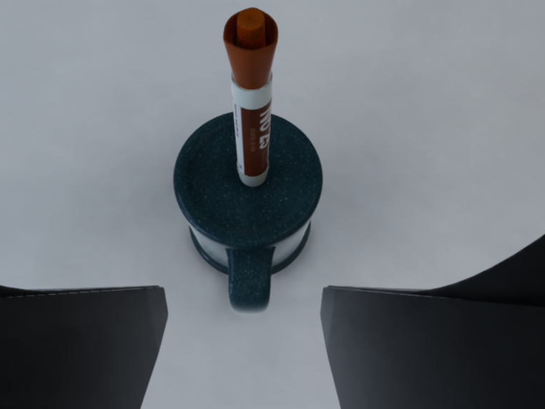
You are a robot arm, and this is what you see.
From the lens, the spot at x=81, y=161 is about 35 cm away.
From the lens, the dark teal mug at x=279, y=228 is about 24 cm away.
From the lens, the spot at x=281, y=199 is about 25 cm away.
From the lens, the spot at x=331, y=152 is about 36 cm away.
